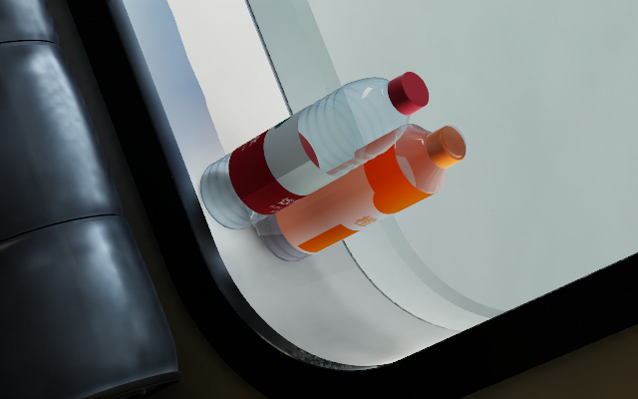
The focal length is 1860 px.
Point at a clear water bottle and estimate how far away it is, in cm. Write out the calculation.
Pixel: (337, 142)
Endpoints: (284, 120), (322, 187)
Apparent span = √((322 − 284)² + (187 − 120)²) = 77 px
Actual span ≈ 6.2 cm
Distance from the camera = focal length × actual span / apparent span = 1860 × 6.2 / 77 = 149.8 cm
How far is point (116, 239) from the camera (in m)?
1.542
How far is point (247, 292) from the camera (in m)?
1.543
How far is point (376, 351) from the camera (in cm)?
152.1
